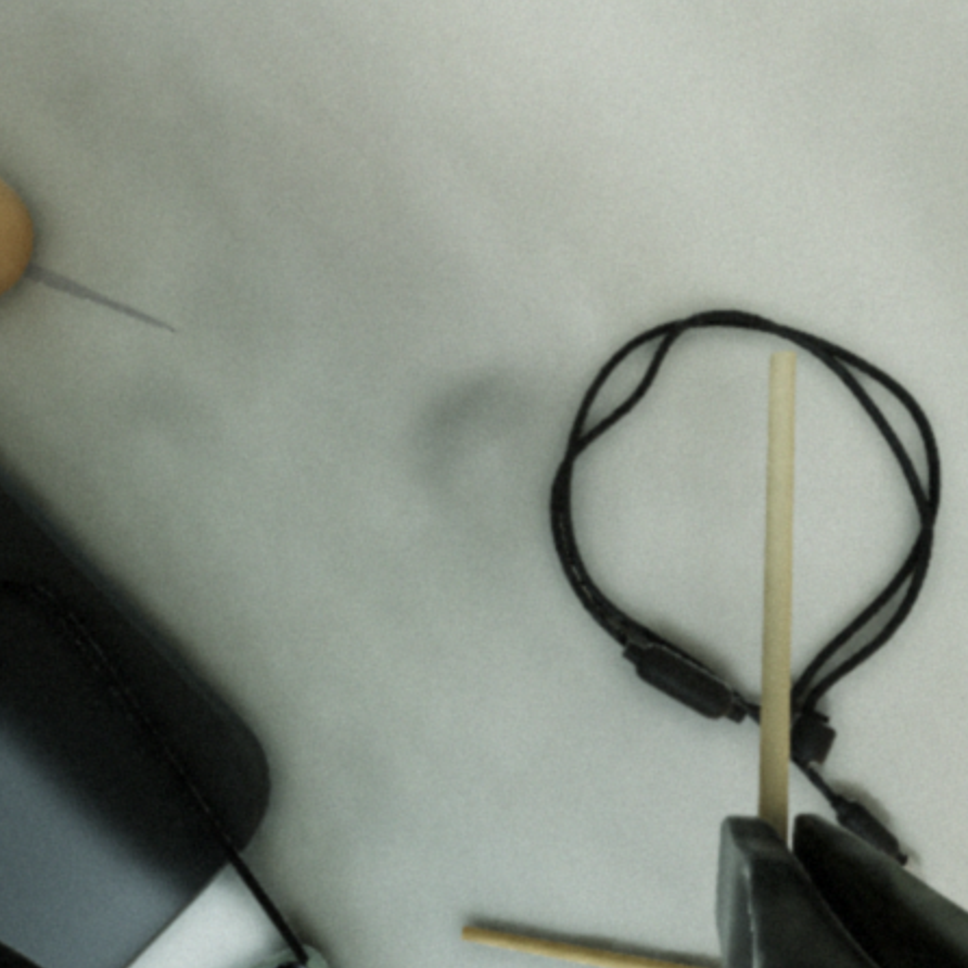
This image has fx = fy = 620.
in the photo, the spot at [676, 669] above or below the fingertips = above
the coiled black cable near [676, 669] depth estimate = 0.21 m
